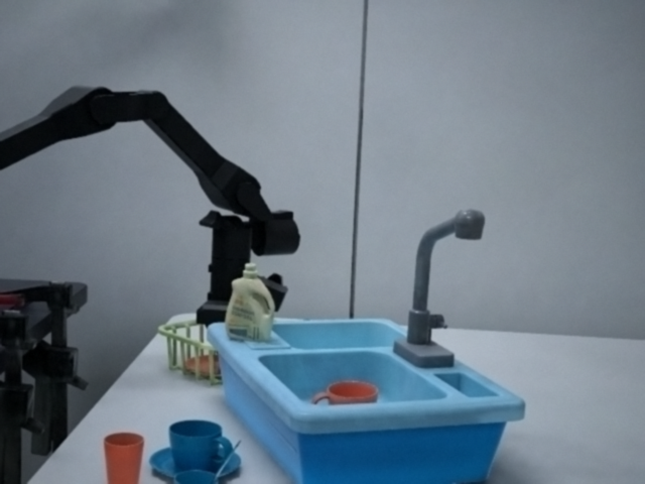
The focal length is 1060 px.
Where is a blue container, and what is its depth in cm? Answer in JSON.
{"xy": [195, 446], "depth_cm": 112.9}
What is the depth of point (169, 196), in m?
1.876
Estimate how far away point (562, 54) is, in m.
1.798
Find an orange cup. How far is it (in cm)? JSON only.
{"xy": [129, 446], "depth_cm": 106.8}
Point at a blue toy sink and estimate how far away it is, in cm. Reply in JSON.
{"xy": [358, 357], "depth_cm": 130.5}
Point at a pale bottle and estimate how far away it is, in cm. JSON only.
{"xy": [247, 305], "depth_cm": 129.8}
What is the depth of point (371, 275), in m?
1.879
